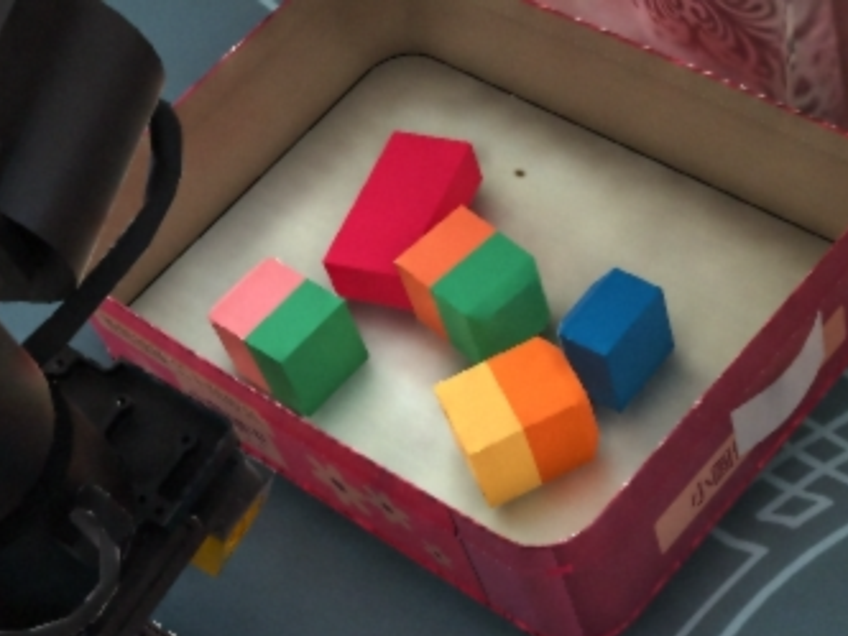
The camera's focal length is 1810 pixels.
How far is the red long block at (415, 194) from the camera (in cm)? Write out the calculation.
Actual span ≈ 6.9 cm
Edge pixels: (360, 299), (446, 137)
Apparent span = √((446 − 360)² + (299 − 137)²) = 183 px
Depth = focal length × actual span ÷ apparent span = 1810 × 6.9 ÷ 183 = 68.2 cm
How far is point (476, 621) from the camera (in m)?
0.596
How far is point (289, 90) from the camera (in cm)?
70.2
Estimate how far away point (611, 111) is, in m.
0.669
